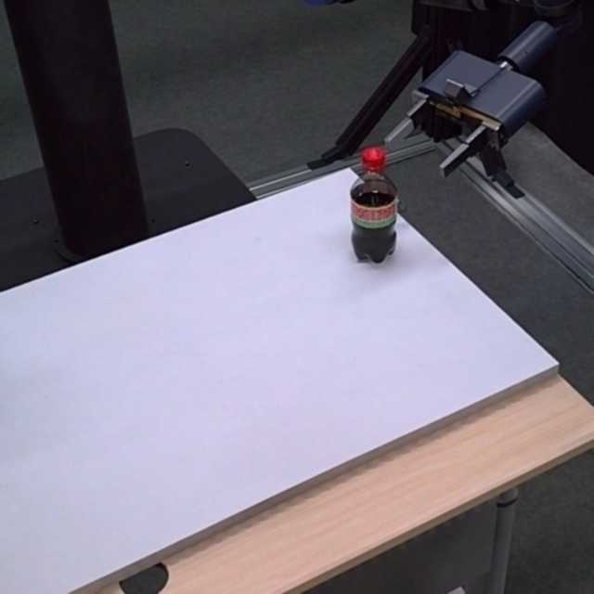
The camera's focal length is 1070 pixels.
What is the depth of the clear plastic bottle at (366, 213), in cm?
138.9
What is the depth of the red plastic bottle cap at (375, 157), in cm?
129.3
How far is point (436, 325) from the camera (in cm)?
134.7
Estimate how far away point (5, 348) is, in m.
1.355
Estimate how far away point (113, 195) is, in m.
1.821
